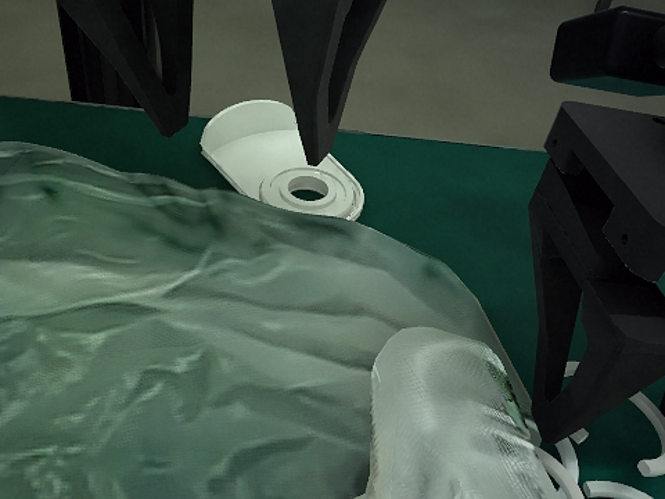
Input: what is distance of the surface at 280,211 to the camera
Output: 29.4 cm
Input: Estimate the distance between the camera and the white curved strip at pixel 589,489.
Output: 23.1 cm
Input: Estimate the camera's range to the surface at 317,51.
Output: 19.2 cm
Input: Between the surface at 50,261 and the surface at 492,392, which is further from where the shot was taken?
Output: The surface at 50,261
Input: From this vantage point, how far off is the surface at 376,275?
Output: 27.2 cm
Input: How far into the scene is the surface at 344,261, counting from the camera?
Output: 27.6 cm
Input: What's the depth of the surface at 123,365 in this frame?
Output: 24.3 cm
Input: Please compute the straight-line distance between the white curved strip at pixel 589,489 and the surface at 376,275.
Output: 10.7 cm
